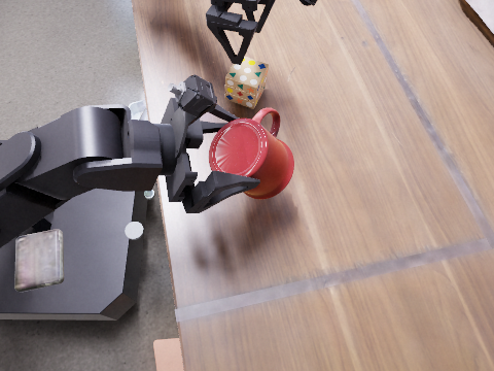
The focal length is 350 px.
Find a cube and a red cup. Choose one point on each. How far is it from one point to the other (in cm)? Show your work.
Cube: pixel (249, 81), depth ~ 57.9 cm
Red cup: pixel (250, 159), depth ~ 40.9 cm
Gap across the image ~ 14.0 cm
Depth gap = 57.9 - 40.9 = 17.0 cm
Straight-line distance = sqrt(gap across the image**2 + depth gap**2) = sqrt(14.0**2 + 17.0**2) = 22.0 cm
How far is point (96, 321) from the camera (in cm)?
127.8
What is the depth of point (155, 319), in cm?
128.3
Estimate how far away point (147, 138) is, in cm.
34.7
